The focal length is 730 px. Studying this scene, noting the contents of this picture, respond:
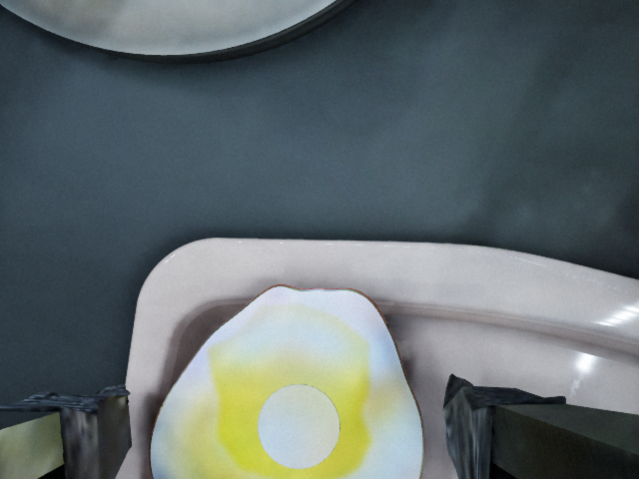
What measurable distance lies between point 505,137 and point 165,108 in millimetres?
77

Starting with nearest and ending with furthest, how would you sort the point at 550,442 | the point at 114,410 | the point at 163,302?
1. the point at 550,442
2. the point at 114,410
3. the point at 163,302

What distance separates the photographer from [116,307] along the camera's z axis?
0.17 metres

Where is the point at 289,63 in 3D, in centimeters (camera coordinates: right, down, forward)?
(-0.7, -4.0, 16.4)

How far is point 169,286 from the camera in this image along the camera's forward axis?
15.4 centimetres

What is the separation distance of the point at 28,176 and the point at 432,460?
0.11m

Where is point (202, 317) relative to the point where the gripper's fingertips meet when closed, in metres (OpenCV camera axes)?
(-0.019, -0.016, 0.013)

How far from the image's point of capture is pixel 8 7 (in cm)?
15.0

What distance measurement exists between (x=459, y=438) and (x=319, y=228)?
0.06m

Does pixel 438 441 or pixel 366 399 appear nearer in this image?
pixel 366 399

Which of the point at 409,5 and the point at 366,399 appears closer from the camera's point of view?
the point at 366,399

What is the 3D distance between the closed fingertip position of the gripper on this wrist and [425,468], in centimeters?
4.1

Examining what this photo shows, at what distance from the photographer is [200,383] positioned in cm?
14.4

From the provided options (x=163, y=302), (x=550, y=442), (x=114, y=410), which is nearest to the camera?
(x=550, y=442)

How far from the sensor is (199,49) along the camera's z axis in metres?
0.15

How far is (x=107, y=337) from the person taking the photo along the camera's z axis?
168 mm

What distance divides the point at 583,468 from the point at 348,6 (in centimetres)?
11.2

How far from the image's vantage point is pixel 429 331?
16.4cm

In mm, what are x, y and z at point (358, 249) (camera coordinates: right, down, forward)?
(8, 2, 153)

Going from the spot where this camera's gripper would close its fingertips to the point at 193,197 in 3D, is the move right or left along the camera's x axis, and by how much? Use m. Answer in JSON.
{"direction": "left", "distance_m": 0.022}

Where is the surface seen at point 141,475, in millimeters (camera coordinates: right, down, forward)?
(-38, 51, 157)

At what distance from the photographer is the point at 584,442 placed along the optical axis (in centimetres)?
8.2

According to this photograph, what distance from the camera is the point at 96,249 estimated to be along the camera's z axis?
0.547 feet

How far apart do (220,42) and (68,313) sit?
2.80 inches

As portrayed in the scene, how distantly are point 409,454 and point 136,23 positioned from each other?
0.10 meters

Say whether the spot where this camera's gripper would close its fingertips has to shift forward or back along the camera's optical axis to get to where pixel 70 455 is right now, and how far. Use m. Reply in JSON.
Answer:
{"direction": "back", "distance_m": 0.030}

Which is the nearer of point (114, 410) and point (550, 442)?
point (550, 442)
